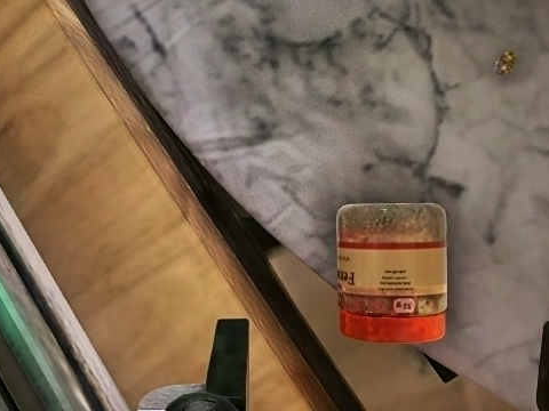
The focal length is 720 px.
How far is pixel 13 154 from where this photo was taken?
0.327m

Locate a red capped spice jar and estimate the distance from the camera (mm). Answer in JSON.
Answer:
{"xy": [405, 271], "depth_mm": 281}

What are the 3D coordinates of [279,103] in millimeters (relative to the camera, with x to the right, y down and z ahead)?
(2, -49, 343)

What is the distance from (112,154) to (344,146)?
10.5cm

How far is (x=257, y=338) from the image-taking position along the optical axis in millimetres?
289

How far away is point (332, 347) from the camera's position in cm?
109.5

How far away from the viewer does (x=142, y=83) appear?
0.366 metres

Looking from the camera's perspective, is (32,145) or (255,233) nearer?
(32,145)

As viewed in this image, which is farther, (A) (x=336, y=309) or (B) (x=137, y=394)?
(A) (x=336, y=309)

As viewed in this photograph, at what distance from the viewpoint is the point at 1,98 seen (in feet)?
1.080

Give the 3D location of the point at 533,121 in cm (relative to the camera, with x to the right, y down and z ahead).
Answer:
(10.9, -3.6, 30.9)

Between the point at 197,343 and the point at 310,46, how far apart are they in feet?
0.482

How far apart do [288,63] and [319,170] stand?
54 mm

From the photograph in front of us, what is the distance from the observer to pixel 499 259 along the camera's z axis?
31.2 centimetres

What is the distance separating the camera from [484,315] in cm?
31.4

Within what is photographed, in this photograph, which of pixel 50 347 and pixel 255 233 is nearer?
pixel 50 347

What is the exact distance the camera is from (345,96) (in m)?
0.333

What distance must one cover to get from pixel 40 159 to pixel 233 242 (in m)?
0.101
